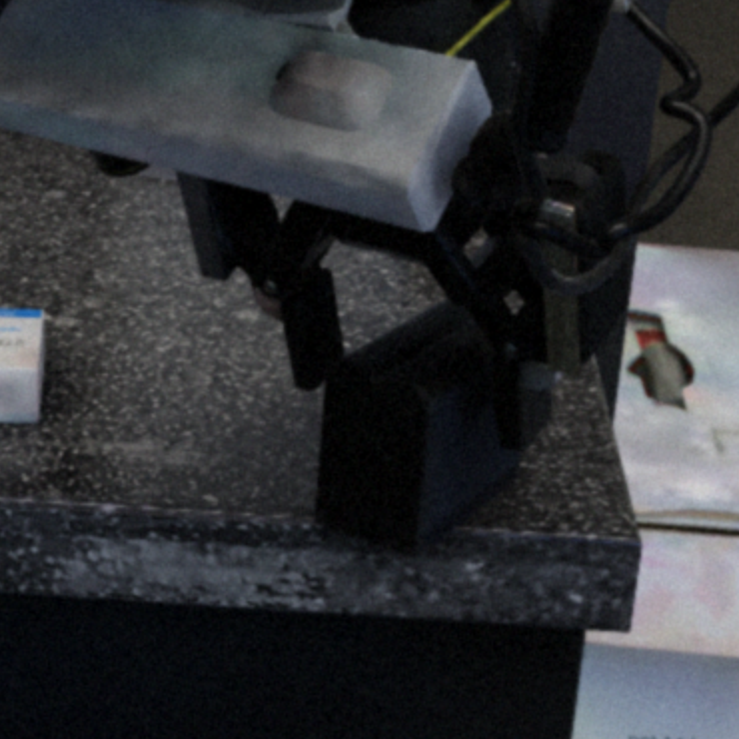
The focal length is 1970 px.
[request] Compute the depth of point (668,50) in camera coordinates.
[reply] 49.2cm
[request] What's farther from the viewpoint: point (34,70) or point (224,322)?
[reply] point (224,322)
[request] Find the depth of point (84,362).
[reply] 74.2cm
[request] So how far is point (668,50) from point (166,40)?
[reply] 12.5cm
